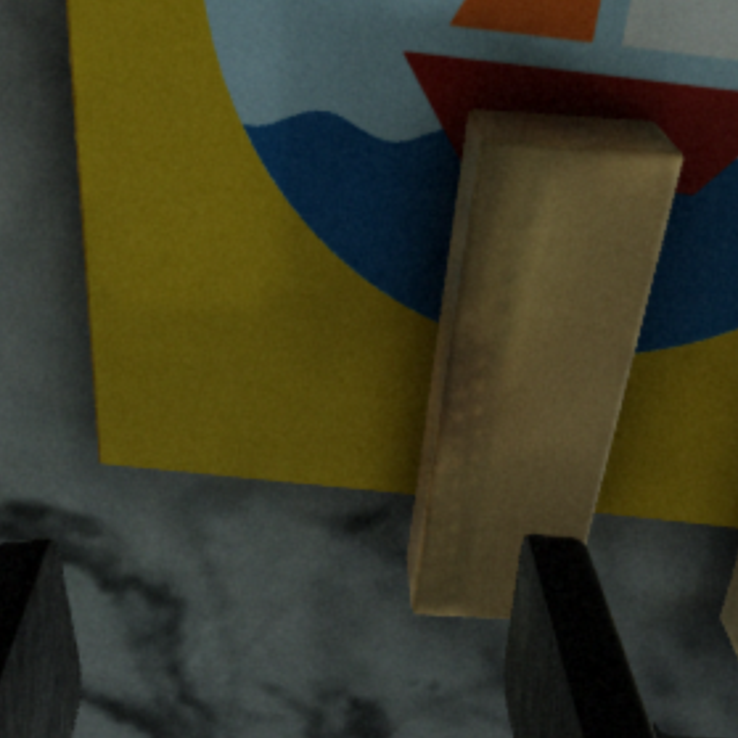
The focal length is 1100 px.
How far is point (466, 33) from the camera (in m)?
0.14
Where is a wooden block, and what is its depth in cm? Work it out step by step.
Location: (556, 218)
Edges: (436, 354), (626, 380)
Size in pixels = √((626 - 436)² + (380 - 354)²) = 192 px
Real size ≈ 2.6 cm
Distance from the camera = focal length × real size / size in pixels = 1100 × 2.6 / 192 = 14.9 cm
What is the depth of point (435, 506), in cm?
16.2
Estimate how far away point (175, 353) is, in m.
0.16
